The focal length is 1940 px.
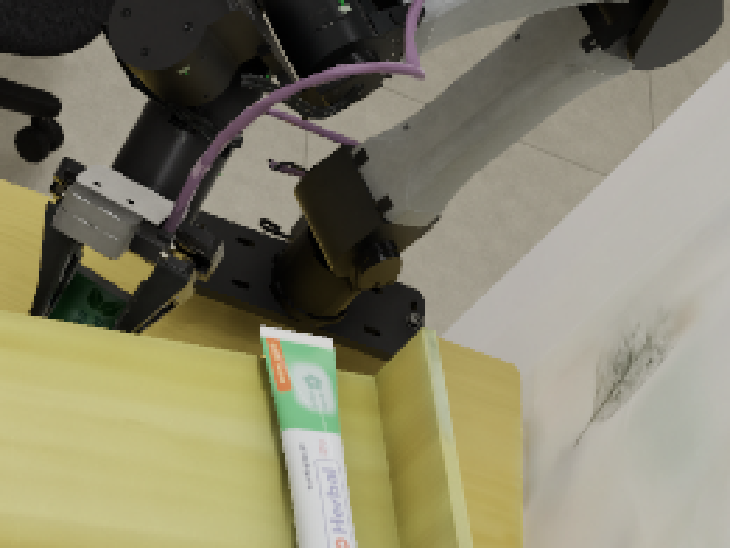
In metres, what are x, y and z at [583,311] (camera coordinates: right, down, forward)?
(0.172, 0.030, 1.566)

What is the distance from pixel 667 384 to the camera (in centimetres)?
135.8

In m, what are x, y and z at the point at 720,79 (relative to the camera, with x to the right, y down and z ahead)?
(0.269, -0.148, 1.507)

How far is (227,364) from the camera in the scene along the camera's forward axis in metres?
0.996

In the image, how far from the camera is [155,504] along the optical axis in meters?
0.927

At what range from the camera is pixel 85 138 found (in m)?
2.541

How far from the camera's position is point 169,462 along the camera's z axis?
944mm

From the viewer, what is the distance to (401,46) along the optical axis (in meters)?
1.108

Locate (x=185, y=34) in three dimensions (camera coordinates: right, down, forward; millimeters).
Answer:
(-94, -127, 1019)

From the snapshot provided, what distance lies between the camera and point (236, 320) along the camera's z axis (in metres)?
1.482

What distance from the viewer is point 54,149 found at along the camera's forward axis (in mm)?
2473

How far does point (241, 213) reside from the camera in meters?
2.605
